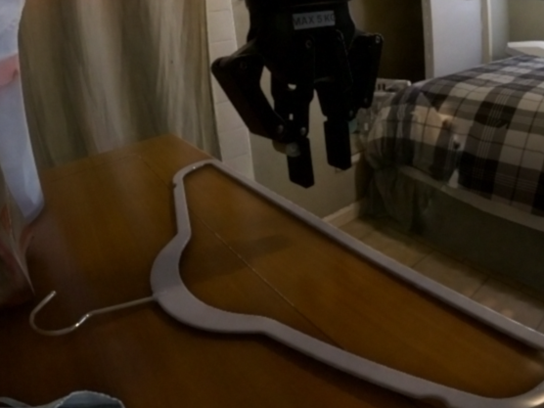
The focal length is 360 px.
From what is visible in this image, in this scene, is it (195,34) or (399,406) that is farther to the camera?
(195,34)

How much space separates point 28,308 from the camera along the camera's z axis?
0.741 ft

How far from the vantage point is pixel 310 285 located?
0.778 ft

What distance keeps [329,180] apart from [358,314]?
1.56 meters

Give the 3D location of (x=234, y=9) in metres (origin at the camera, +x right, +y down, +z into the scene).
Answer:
(-0.138, -0.705, 1.168)

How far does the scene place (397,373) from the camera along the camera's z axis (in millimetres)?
156

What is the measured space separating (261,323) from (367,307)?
0.211ft

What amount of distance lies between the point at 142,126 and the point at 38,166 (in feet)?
1.15

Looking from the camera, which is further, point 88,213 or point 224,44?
point 224,44

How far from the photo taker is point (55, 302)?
23.3 cm

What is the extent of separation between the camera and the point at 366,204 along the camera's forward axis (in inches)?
74.92

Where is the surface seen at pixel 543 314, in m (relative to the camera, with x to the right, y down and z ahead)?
(1.033, 0.470, 1.075)

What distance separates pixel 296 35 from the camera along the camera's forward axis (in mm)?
206

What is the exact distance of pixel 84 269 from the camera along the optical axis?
0.27 meters

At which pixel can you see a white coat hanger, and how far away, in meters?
(171, 299), 0.227 meters

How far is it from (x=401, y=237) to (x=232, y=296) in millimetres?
1619

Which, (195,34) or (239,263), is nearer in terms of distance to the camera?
(239,263)

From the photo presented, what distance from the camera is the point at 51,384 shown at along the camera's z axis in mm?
168
